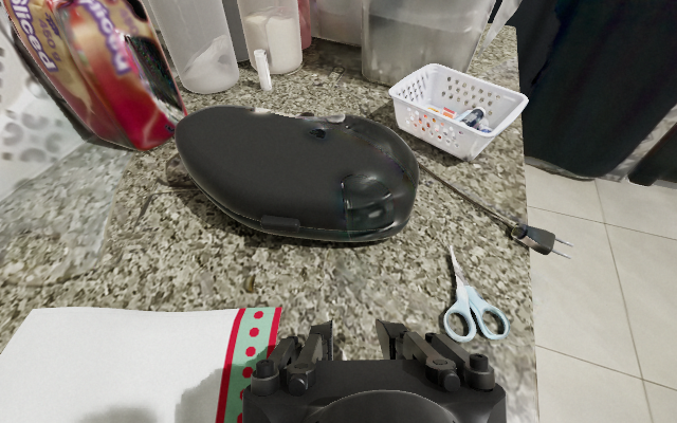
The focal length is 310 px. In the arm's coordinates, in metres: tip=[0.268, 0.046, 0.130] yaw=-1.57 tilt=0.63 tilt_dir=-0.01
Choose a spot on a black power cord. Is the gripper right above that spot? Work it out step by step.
Black power cord: at (534, 238)
Spot straight below the gripper: (352, 342)
Offset right in the image ≈ 0.188 m
Offset up in the image ≈ 0.092 m
Image right, in the arm's axes = (cos(yaw), sin(yaw)) = (cos(-1.57), sin(-1.57)) = (0.001, -1.000)
Image up, in the arm's axes = (-sin(yaw), cos(yaw)) = (1.000, 0.001)
Move = offset right × image right + offset up × image up = 0.188 × (0.001, -1.000) + 0.092 × (1.000, 0.001) = (0.092, -0.188) m
New position = tip + move = (0.268, 0.046) + (0.092, -0.188) = (0.360, -0.142) m
Distance to move = √(0.092² + (-0.188)²) = 0.209 m
Lined up (within 0.02 m)? 0.209 ≥ 0.02, so no
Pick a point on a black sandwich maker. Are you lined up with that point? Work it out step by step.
Black sandwich maker: at (306, 198)
Spot straight below the gripper: (352, 342)
Offset right in the image ≈ -0.037 m
Offset up in the image ≈ 0.099 m
Image right, in the arm's axes = (cos(yaw), sin(yaw)) = (cos(-1.57), sin(-1.57)) = (0.001, -1.000)
Image up, in the arm's axes = (-sin(yaw), cos(yaw)) = (1.000, 0.001)
Move = offset right × image right + offset up × image up = -0.037 × (0.001, -1.000) + 0.099 × (1.000, 0.001) = (0.099, 0.037) m
New position = tip + move = (0.268, 0.046) + (0.099, 0.037) = (0.367, 0.083) m
Distance to move = √(0.099² + 0.037²) = 0.106 m
Lined up (within 0.02 m)? 0.106 ≥ 0.02, so no
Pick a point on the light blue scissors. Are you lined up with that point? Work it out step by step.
Light blue scissors: at (467, 296)
Spot straight below the gripper: (352, 342)
Offset right in the image ≈ 0.103 m
Offset up in the image ≈ 0.033 m
Image right, in the arm's axes = (cos(yaw), sin(yaw)) = (cos(-1.57), sin(-1.57)) = (0.001, -1.000)
Image up, in the arm's axes = (-sin(yaw), cos(yaw)) = (1.000, 0.001)
Move = offset right × image right + offset up × image up = 0.103 × (0.001, -1.000) + 0.033 × (1.000, 0.001) = (0.033, -0.103) m
New position = tip + move = (0.268, 0.046) + (0.033, -0.103) = (0.301, -0.057) m
Distance to move = √(0.033² + (-0.103)²) = 0.108 m
Lined up (within 0.02 m)? 0.108 ≥ 0.02, so no
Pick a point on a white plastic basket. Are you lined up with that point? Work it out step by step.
White plastic basket: at (431, 72)
Spot straight below the gripper: (352, 342)
Offset right in the image ≈ 0.135 m
Offset up in the image ≈ 0.370 m
Image right, in the arm's axes = (cos(yaw), sin(yaw)) = (cos(-1.57), sin(-1.57)) = (0.001, -1.000)
Image up, in the arm's axes = (-sin(yaw), cos(yaw)) = (1.000, 0.001)
Move = offset right × image right + offset up × image up = 0.135 × (0.001, -1.000) + 0.370 × (1.000, 0.001) = (0.370, -0.135) m
New position = tip + move = (0.268, 0.046) + (0.370, -0.135) = (0.638, -0.089) m
Distance to move = √(0.370² + (-0.135)²) = 0.394 m
Lined up (within 0.02 m)? 0.394 ≥ 0.02, so no
